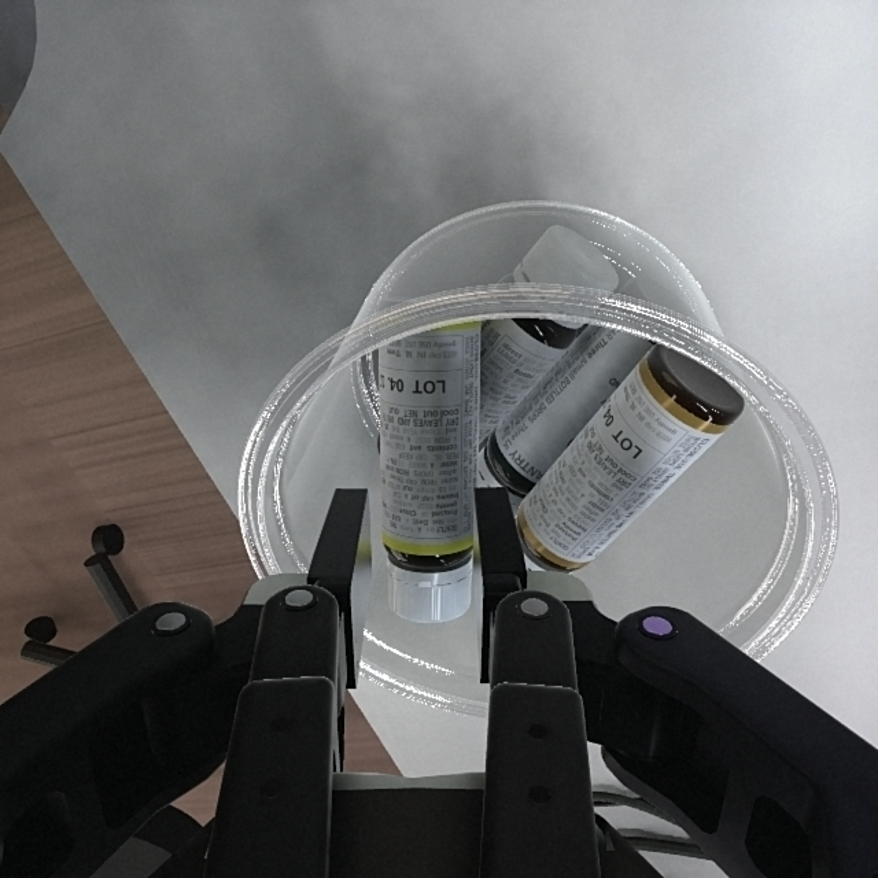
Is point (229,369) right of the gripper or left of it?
left
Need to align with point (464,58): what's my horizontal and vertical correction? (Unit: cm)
0.9 right and 9.6 up
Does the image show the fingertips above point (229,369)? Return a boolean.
False
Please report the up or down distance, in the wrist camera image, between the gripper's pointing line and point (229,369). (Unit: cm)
1.5 up
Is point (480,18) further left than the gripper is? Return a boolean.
False
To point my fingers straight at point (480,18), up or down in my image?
up
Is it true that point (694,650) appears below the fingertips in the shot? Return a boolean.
True
